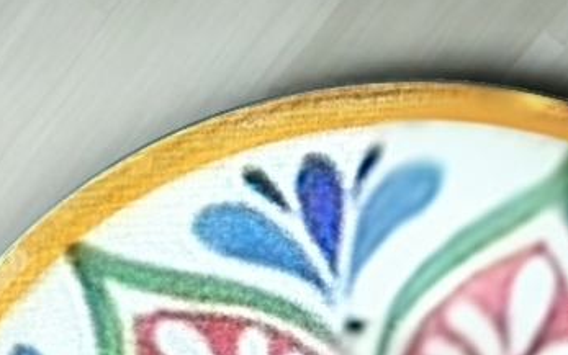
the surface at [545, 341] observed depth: 294mm.
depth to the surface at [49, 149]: 303mm.
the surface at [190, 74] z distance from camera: 298mm.
